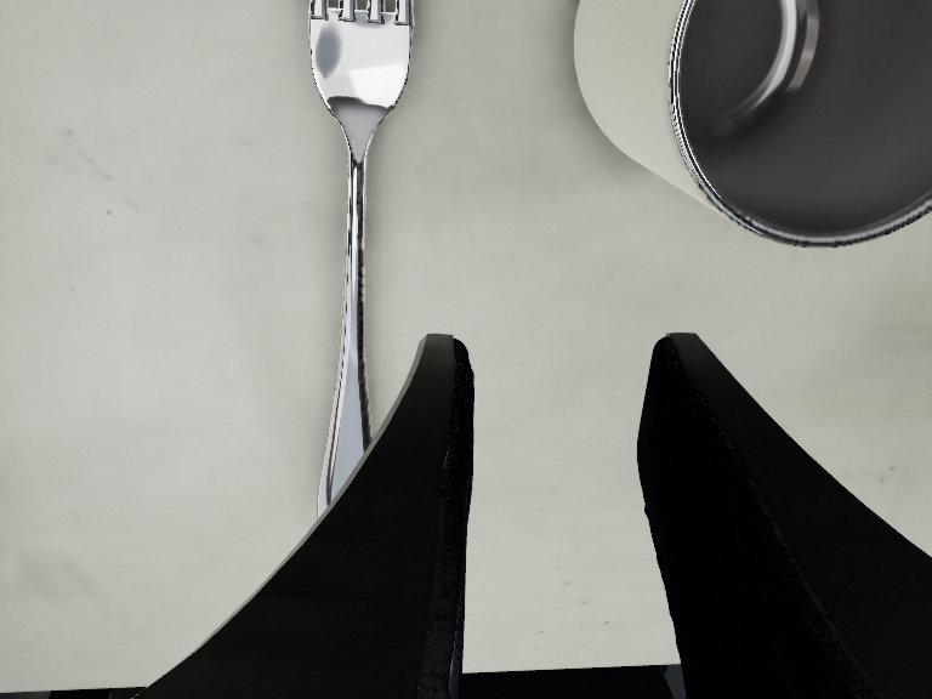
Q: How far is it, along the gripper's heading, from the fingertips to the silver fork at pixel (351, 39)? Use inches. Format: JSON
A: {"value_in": 5.2}
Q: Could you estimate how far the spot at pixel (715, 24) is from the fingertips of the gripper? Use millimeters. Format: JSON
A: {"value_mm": 147}
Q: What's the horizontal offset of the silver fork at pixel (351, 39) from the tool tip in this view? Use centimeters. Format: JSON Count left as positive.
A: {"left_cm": 3.9}
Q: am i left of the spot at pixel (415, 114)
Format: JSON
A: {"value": false}
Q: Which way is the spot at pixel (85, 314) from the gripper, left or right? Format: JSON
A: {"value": "left"}
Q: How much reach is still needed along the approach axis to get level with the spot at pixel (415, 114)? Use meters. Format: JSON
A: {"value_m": 0.132}
